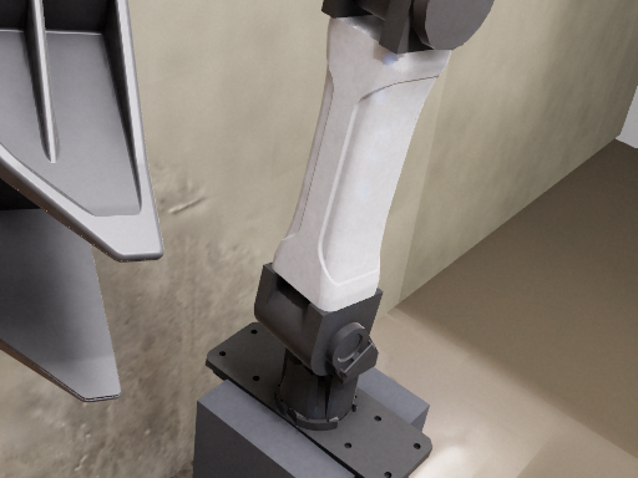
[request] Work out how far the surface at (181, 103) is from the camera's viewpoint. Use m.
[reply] The surface at (181, 103) appears at a camera distance of 1.20 meters.
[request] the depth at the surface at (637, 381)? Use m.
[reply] The estimated depth of the surface at (637, 381) from the camera is 2.04 meters.
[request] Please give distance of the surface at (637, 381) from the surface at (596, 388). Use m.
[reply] From the surface at (637, 381) to the surface at (596, 388) it is 0.11 meters.
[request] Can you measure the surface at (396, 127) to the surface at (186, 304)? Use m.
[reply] In the real scene, the surface at (396, 127) and the surface at (186, 304) are separated by 0.92 meters, point to point.
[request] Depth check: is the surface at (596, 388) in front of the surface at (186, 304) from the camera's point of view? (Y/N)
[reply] N
